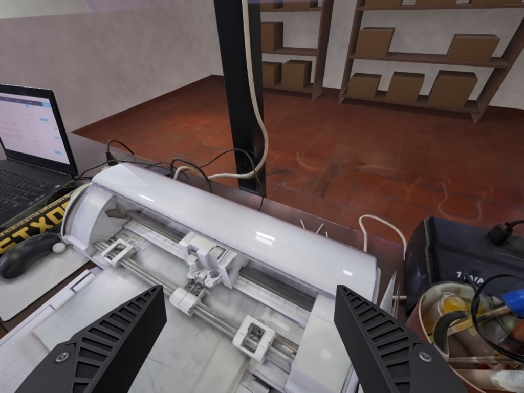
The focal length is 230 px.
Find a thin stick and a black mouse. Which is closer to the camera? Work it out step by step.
Thin stick: at (481, 360), depth: about 28.5 cm
Black mouse: at (15, 264), depth: about 45.6 cm
Compare the depths: 28.5 < 45.6
Closer to the camera: thin stick
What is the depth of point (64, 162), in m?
0.677
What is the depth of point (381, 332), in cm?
10.6
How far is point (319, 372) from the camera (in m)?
0.267
